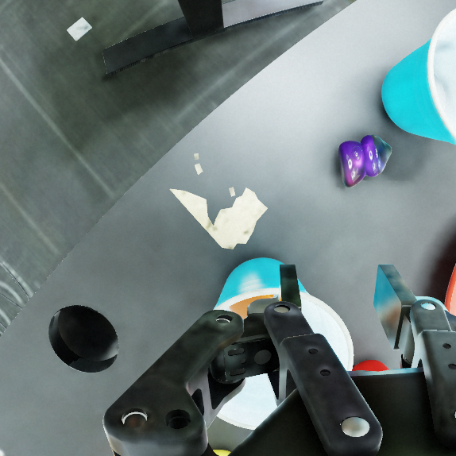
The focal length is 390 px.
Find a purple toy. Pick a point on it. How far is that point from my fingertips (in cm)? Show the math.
Where the fingertips would meet: at (335, 283), depth ~ 17.3 cm
Purple toy: at (367, 154), depth ~ 28.2 cm
Ahead = object depth - fingertip depth = 28.2 - 17.3 = 10.9 cm
Right of the fingertips ~ 4.3 cm
Down from the fingertips ~ -8.9 cm
Straight-line distance = sqrt(ahead**2 + right**2 + down**2) = sqrt(10.9**2 + 4.3**2 + (-8.9)**2) = 14.7 cm
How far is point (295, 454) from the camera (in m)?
0.073
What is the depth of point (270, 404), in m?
0.247
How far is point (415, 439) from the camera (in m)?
0.076
